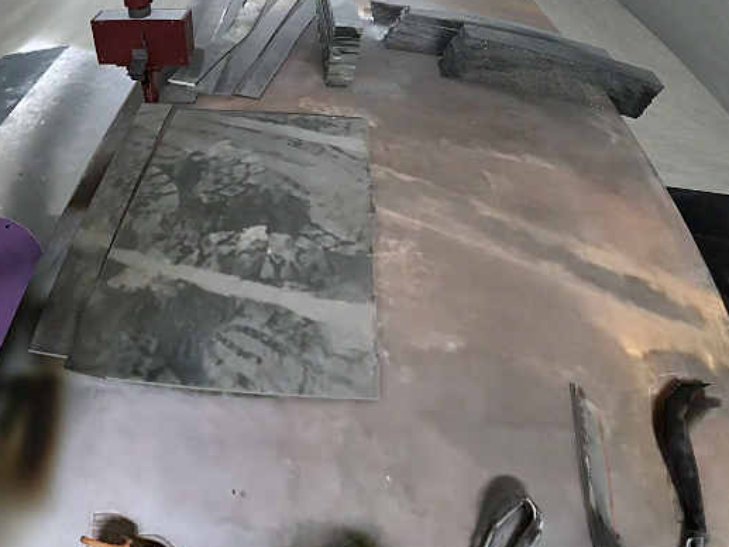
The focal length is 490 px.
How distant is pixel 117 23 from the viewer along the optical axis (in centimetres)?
61.9

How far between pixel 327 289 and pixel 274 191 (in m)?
0.178

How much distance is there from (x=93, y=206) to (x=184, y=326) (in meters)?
0.241

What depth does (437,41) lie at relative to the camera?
966 millimetres

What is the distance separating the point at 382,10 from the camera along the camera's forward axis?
103.0cm

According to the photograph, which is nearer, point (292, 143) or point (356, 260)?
point (356, 260)

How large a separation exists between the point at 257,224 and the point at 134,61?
13.96 inches

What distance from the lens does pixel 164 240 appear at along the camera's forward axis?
1.914 feet

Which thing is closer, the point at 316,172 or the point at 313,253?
the point at 313,253

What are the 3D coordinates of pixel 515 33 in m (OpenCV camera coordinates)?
(0.334, -0.502, 0.933)

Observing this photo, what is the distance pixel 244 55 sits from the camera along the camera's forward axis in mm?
882

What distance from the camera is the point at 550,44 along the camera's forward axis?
93.0 cm

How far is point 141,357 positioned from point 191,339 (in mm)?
58

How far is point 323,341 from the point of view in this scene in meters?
0.535

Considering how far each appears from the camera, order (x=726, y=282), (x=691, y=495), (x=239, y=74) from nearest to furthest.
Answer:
(x=691, y=495)
(x=239, y=74)
(x=726, y=282)

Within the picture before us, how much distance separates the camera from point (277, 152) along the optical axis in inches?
28.14

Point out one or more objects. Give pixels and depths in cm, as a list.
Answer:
- mottled grey sheet (224, 240): 59.9 cm
- flat grey strip (45, 339): 47.1 cm

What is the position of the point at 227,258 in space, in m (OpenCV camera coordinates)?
(-0.166, -0.017, 0.582)
